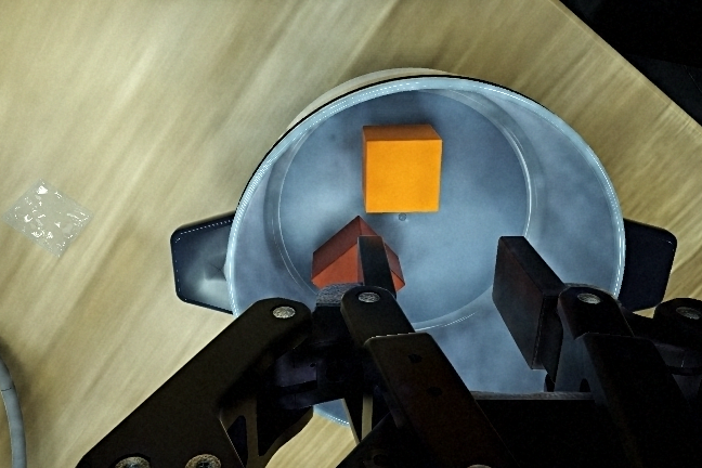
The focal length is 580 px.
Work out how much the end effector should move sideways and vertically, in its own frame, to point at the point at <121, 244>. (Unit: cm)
Left: 12.0 cm, down: 2.3 cm
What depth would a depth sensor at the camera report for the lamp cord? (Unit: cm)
About 26.5 cm
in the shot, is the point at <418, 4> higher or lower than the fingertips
Higher
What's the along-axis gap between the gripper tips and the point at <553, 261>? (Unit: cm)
About 4.5 cm
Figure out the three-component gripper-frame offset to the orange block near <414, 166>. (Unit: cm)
Left: 0.3 cm, up: 2.0 cm, forward: 3.7 cm
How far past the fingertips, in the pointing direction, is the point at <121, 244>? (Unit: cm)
About 6.7 cm
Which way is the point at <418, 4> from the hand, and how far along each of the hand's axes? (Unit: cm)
Left: 0.1 cm, up: 7.1 cm, forward: 6.6 cm
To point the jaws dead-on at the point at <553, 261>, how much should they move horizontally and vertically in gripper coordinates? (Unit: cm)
Right: 5.3 cm, down: 1.9 cm
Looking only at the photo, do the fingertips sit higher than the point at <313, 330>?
Yes
